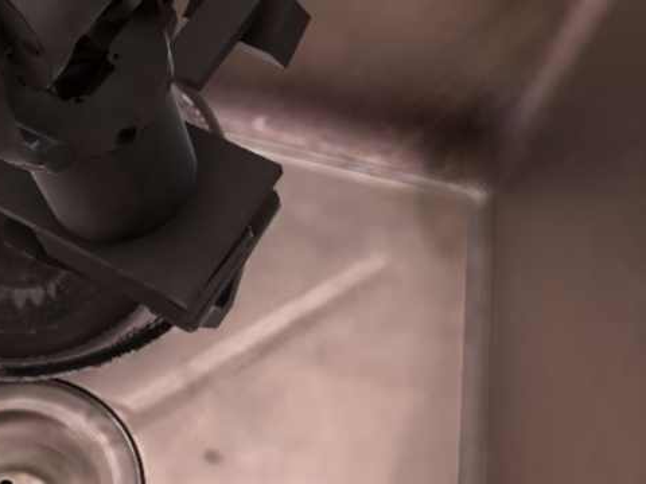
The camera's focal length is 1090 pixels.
Input: What's the length of the vector from the spot at (514, 39) to the spot at (202, 264) (centimeters)? A rough figure will do.
Output: 23
Input: What's the length of the vector from the spot at (160, 69) to the spot at (171, 199) (centimeters)? A rough figure will do.
Output: 6
Input: What's the length of the vector from the spot at (447, 374) to the spot at (411, 167) (centimeters)? A rough figure will do.
Output: 13
Input: In terms of distance from the camera, does the spot at (447, 374) exceed the spot at (202, 264)?
Output: Yes
Input: What's the camera's distance to the spot at (160, 69) (centimeters)? A rough figure will do.
Output: 35
Input: Tell me the distance from the camera to the spot at (514, 39). Report lengths in centimeters. A rough figure will do.
Output: 54
Input: How far is the spot at (411, 167) from me, looking through this camera (centimeters)? A rough figure will do.
Output: 63
Input: does the camera sit more than 90 cm from the spot at (171, 199)
Output: No
